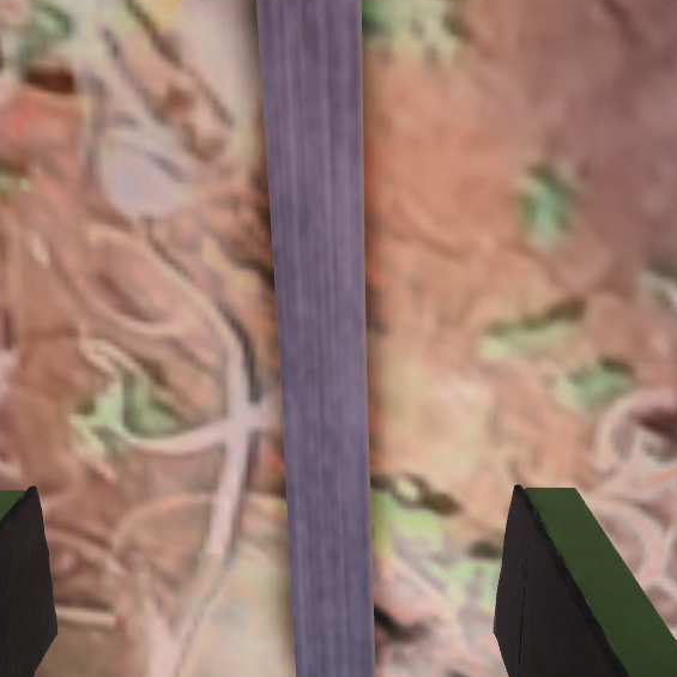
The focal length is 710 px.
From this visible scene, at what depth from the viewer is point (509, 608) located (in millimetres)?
94

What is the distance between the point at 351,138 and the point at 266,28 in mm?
34

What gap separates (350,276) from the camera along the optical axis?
0.199 metres

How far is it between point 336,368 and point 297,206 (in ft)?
0.157

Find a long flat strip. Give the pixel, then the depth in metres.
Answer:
(319, 381), 0.207 metres

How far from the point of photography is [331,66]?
0.596 feet

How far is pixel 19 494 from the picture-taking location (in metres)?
0.094

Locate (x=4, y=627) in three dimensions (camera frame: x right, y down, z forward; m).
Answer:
(-0.040, 0.035, 0.084)

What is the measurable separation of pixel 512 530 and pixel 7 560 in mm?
64

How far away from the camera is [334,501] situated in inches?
8.64

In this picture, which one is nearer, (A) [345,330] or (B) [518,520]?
(B) [518,520]

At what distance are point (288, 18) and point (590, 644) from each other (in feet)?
0.524

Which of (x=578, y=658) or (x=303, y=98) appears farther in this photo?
(x=303, y=98)

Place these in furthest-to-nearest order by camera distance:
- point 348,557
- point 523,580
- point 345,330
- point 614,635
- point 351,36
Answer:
point 348,557, point 345,330, point 351,36, point 523,580, point 614,635

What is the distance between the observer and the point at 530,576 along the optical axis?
0.284 ft

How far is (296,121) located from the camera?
0.609 ft

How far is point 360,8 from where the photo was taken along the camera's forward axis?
0.179 m

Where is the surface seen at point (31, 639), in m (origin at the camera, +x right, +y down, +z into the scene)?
(-0.040, 0.039, 0.092)
